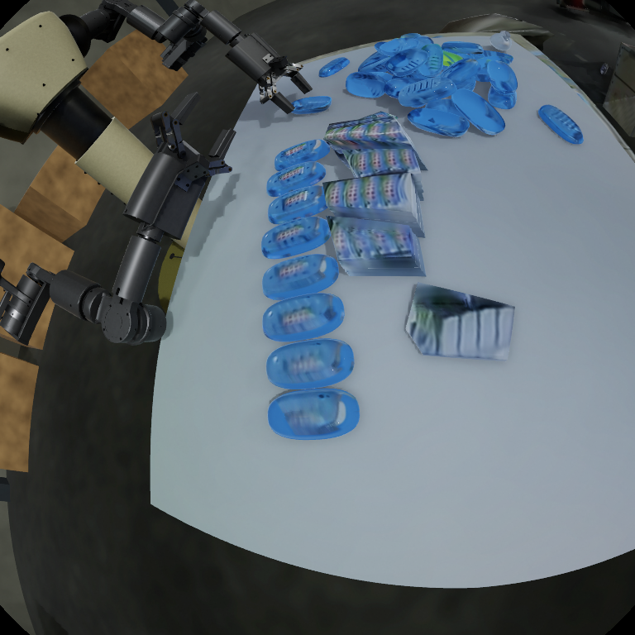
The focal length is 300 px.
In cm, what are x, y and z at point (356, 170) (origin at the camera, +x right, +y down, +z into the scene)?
(5.4, -20.1, 36.9)

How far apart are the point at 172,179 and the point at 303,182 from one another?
0.22m

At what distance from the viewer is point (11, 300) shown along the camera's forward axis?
0.33 metres

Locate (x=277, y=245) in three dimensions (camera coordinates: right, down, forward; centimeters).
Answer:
(-5.8, -10.3, 41.6)

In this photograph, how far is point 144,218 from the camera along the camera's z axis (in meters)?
0.31

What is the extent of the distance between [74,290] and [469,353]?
0.55 meters

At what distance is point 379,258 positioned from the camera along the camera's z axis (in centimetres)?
32.5

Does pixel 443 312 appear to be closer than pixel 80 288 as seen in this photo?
Yes

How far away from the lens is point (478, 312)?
11.48 inches

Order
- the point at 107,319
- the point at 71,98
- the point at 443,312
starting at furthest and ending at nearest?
1. the point at 71,98
2. the point at 107,319
3. the point at 443,312

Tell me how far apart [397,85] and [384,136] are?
228mm

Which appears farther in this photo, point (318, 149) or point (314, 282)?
point (318, 149)

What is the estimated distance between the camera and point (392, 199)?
0.32 metres

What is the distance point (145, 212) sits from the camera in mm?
312

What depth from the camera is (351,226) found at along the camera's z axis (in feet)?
1.15

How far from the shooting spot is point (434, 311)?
1.023 feet

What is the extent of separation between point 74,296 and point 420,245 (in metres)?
0.51

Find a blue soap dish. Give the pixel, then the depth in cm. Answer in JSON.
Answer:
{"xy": [310, 107], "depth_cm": 57.0}
